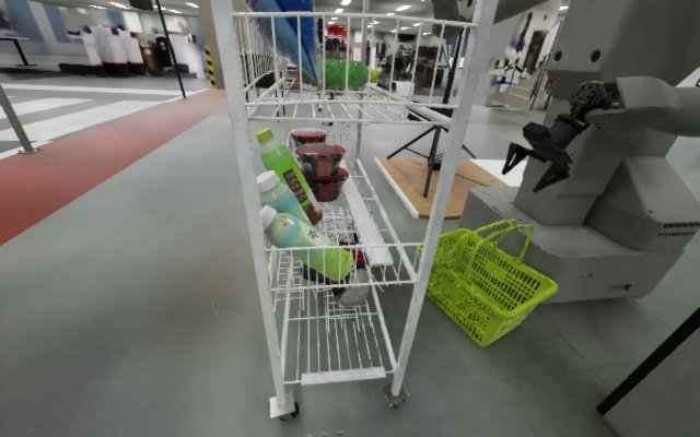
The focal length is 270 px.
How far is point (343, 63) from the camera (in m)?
0.628
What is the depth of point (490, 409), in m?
0.653
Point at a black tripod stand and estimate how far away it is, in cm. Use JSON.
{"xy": [433, 155], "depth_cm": 174.1}
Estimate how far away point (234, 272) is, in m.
1.010
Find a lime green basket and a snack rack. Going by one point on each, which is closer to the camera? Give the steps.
Lime green basket: pixel (499, 325), depth: about 71.5 cm
Snack rack: pixel (474, 49), depth: about 28.0 cm
Depths: 28.0 < 71.5
Answer: snack rack
